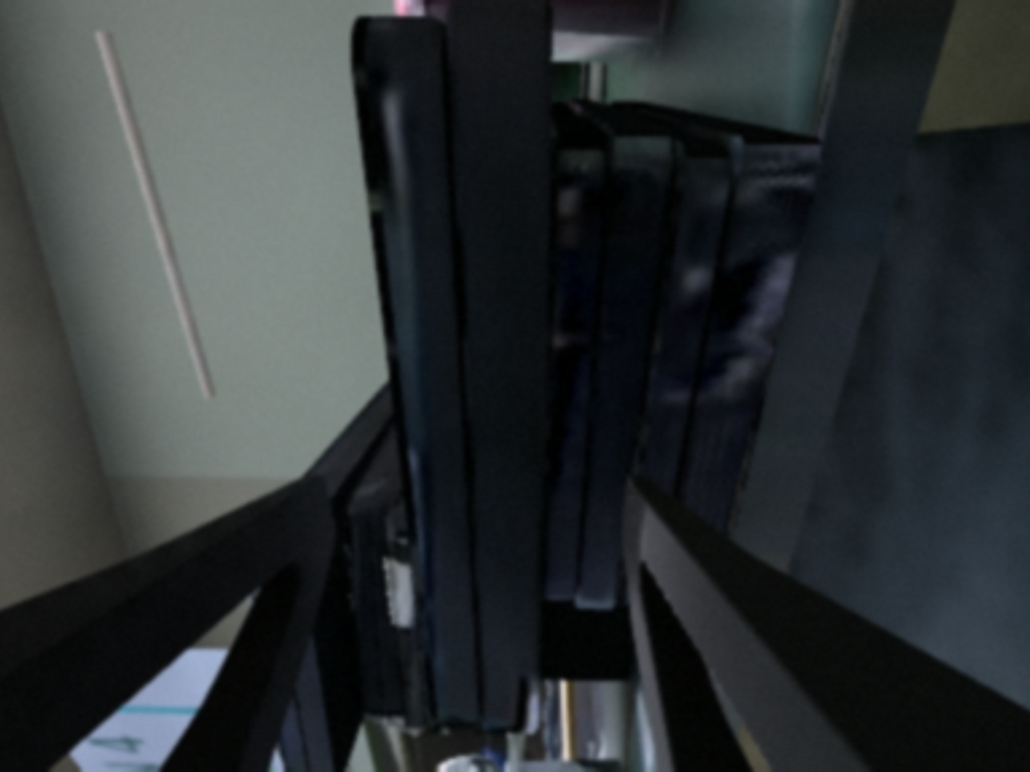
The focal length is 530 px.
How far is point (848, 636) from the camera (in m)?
0.043
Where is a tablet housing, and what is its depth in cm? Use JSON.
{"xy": [473, 127], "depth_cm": 7.3}
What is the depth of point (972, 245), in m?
0.243
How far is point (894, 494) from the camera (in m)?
0.294
